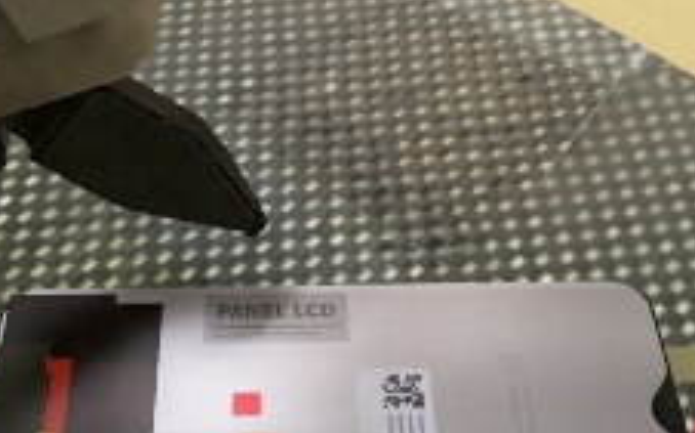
Estimate the distance between the camera and the point at (342,290). Roughly is fine.
Answer:
around 11 inches
Under 8 inches from the camera, the point at (613,241)?
Answer:
nope
What distance separates the point at (355,1) from the camera? Roughly is fine.
Answer:
around 14 inches
Estimate the camera's range to the point at (139,302). Roughly is fine.
Answer:
around 11 inches
If I drew a straight line from the point at (342,290) to the point at (588,360), how long would it be? Roughly is fine.
Answer:
around 2 inches
Can you estimate how far the point at (355,1) is from the point at (139,302)? Roughly is fine.
Answer:
around 5 inches
